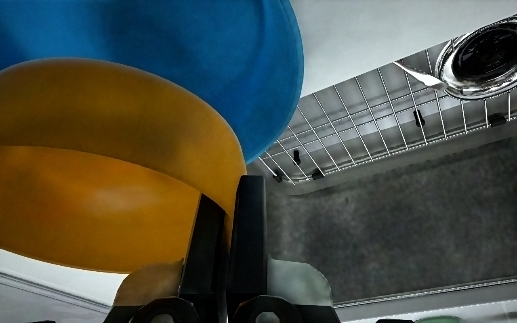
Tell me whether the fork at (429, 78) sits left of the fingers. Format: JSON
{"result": false}

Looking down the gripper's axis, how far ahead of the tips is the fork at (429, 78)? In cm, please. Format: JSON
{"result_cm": 33.3}

